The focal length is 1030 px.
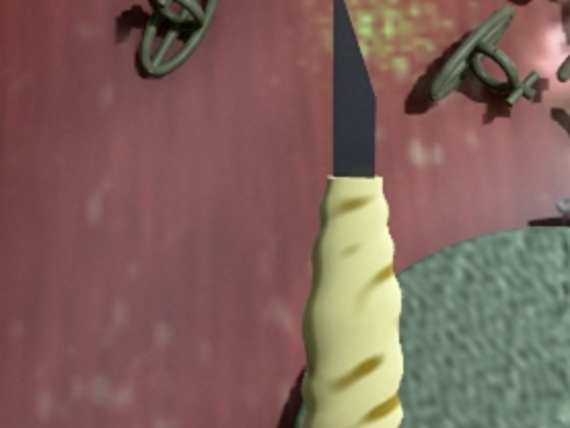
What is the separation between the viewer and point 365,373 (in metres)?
0.105

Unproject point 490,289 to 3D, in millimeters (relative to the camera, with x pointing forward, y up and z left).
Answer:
(215, -16, -44)

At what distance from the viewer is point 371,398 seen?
0.345ft

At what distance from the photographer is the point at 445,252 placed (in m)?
0.218

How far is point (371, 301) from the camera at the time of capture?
10.3 centimetres

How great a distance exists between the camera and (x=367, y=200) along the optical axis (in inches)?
4.02

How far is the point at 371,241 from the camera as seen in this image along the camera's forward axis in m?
0.103

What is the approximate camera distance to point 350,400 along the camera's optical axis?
10.5 cm

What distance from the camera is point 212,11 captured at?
247mm

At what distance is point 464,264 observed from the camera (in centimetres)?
21.7
